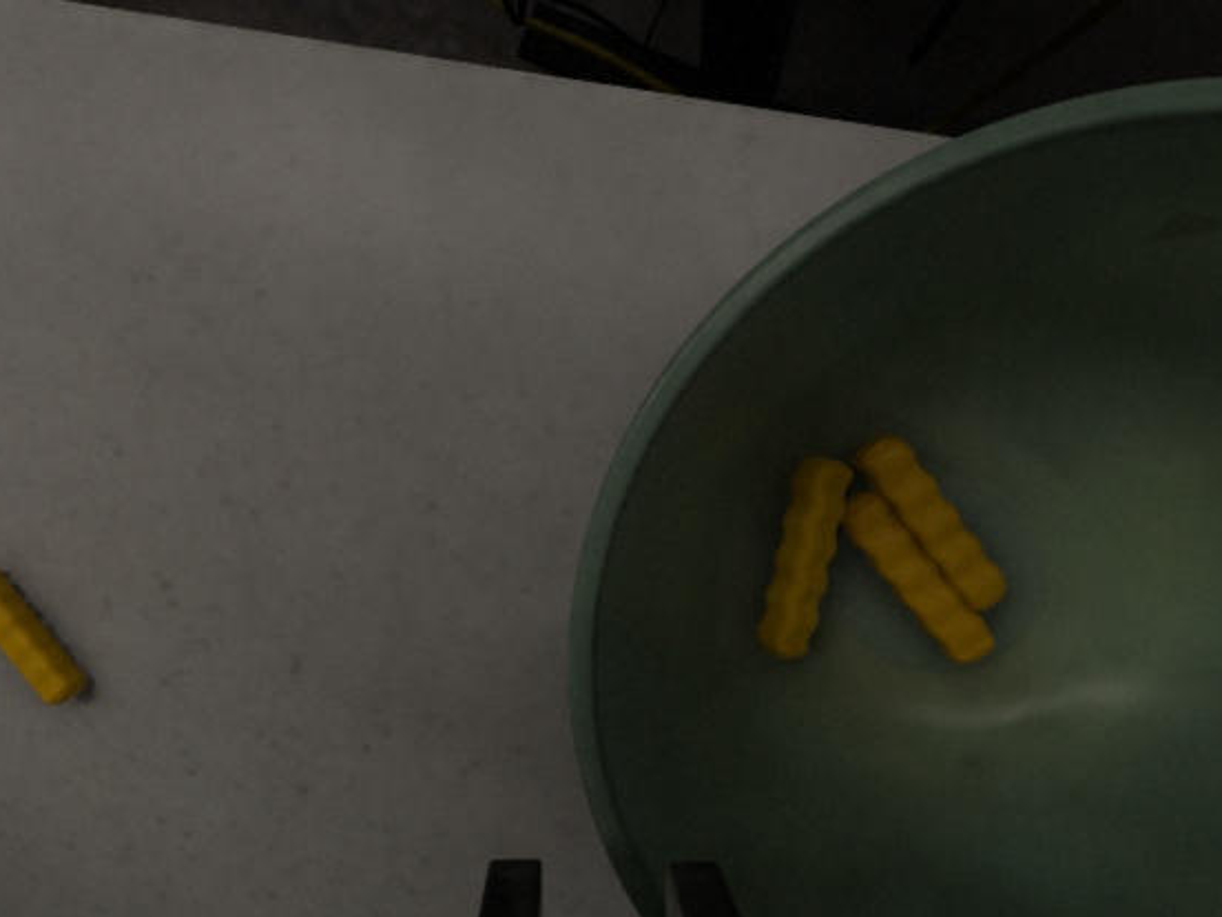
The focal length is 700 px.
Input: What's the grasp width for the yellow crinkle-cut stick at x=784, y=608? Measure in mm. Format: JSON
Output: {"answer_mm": 13}
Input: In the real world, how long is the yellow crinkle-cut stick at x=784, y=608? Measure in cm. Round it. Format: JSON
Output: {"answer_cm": 5}
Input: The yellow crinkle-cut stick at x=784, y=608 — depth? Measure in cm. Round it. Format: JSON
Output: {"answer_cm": 17}
